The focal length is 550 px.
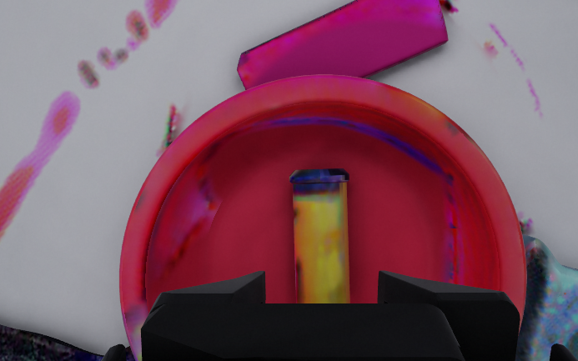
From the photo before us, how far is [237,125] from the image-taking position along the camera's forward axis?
24.9 cm

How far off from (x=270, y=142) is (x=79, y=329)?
0.487 feet

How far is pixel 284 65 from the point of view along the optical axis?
11.28 inches

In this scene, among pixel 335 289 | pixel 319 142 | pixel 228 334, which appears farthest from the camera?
pixel 319 142

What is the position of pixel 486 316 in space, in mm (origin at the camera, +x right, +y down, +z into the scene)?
(48, 33, 132)

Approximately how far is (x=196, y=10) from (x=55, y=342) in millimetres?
193

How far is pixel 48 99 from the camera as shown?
0.30 meters

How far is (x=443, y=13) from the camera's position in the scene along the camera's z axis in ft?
0.96

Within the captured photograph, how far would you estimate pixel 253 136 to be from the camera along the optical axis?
0.27 m

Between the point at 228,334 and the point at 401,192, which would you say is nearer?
the point at 228,334

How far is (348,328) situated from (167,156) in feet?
0.49

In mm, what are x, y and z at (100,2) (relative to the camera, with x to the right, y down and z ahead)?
(-102, -97, 301)

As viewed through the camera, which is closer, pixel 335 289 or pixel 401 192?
pixel 335 289

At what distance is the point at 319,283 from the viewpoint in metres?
0.27

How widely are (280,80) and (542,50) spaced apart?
14.8 centimetres

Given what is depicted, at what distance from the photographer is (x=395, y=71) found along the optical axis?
0.29 m

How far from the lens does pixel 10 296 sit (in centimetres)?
30.8
